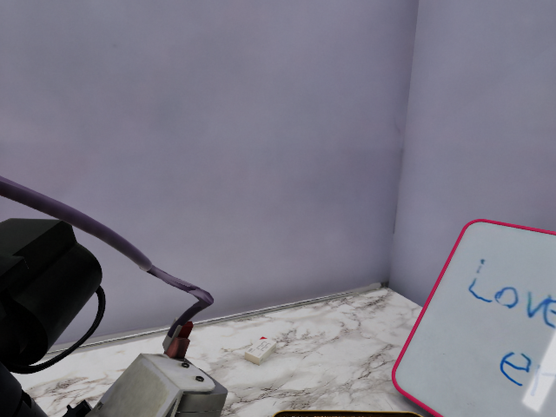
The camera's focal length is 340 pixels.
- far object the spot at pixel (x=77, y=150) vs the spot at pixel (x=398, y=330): the spot at pixel (x=398, y=330)
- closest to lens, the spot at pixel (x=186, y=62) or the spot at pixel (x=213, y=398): the spot at pixel (x=213, y=398)
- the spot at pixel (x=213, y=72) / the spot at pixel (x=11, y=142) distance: 13.1 in
